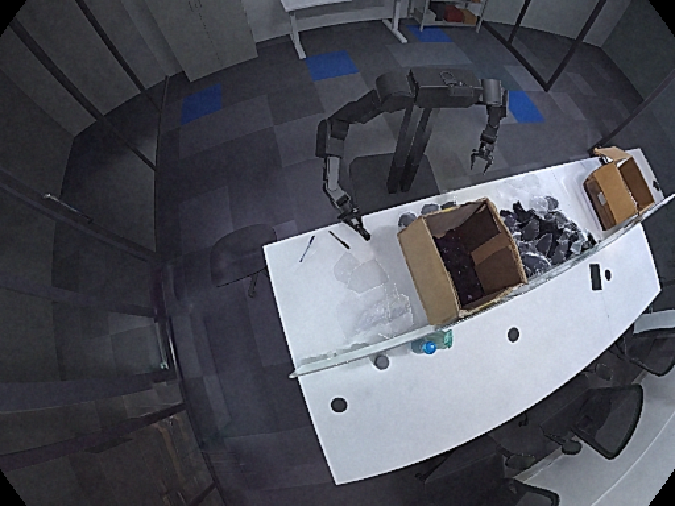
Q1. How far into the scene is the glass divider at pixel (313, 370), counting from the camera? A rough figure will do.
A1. ~0.82 m

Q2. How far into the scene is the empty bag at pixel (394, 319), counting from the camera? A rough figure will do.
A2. ~1.06 m

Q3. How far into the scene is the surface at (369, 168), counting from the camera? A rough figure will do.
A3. ~1.92 m

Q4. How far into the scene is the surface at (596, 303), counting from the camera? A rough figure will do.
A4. ~1.11 m

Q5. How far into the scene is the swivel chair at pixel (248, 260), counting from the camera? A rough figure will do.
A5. ~1.53 m

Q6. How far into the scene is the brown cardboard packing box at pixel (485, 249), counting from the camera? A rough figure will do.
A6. ~1.08 m

